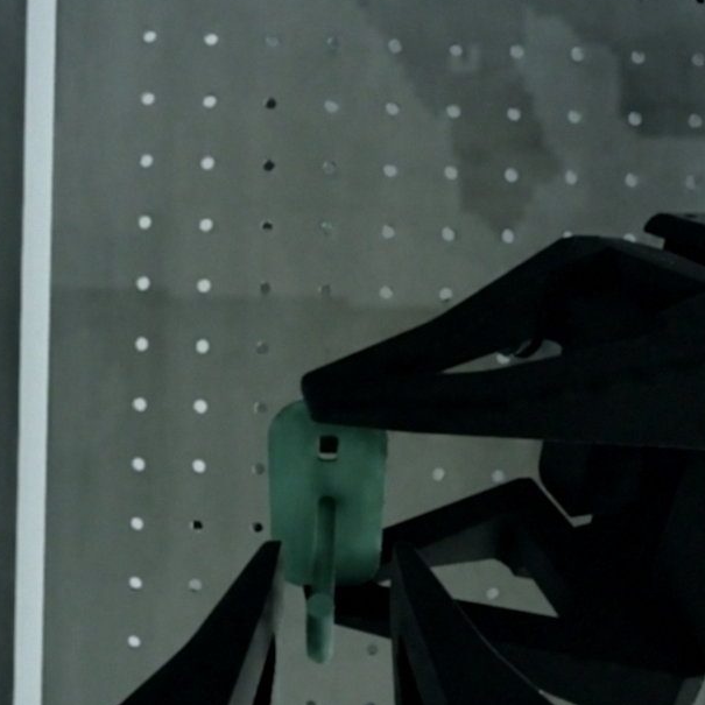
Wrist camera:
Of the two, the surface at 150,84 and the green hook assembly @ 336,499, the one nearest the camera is the green hook assembly @ 336,499.
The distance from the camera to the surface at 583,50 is 0.267 m.
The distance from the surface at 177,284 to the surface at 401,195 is 0.103 m.
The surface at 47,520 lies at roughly 0.256 m from the camera.
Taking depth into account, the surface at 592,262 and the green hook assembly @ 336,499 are 0.075 m apart.
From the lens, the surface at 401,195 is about 0.263 m away.
